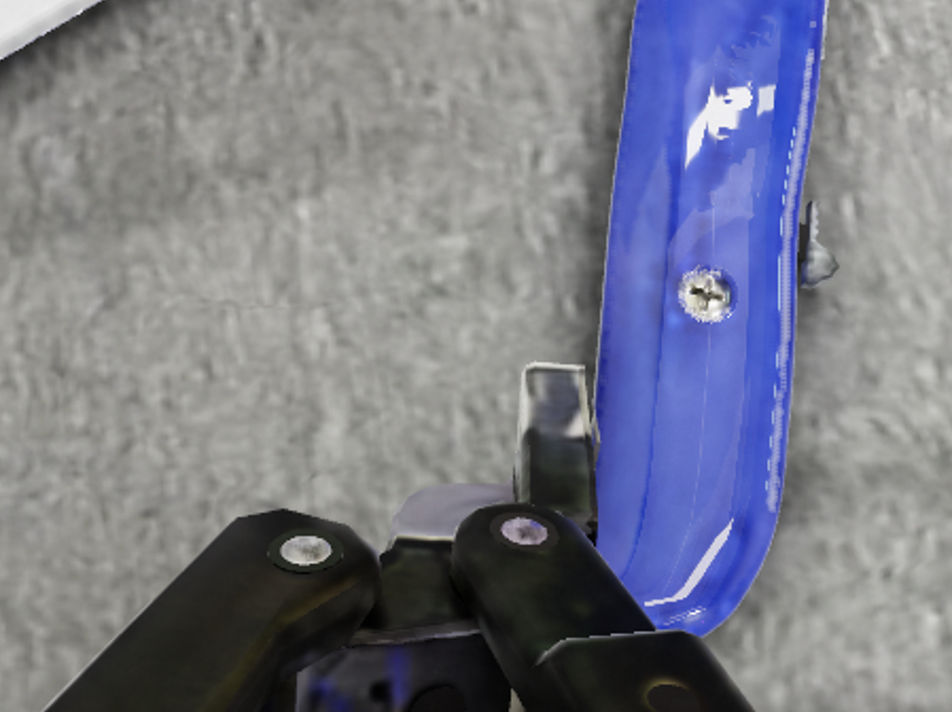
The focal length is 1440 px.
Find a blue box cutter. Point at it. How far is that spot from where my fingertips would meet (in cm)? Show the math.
Where the fingertips would meet: pixel (785, 452), depth ≈ 17.3 cm
Blue box cutter: pixel (662, 405), depth ≈ 22.5 cm
Ahead = object depth − fingertip depth = 22.5 − 17.3 = 5.2 cm
Right of the fingertips ≈ -0.8 cm
Down from the fingertips ≈ -0.2 cm
Straight-line distance = √(ahead² + right² + down²) = √(5.2² + (-0.8)² + (-0.2)²) = 5.3 cm
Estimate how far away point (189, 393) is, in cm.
23.9
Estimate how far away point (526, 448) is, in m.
0.146
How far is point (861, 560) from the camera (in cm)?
23.0
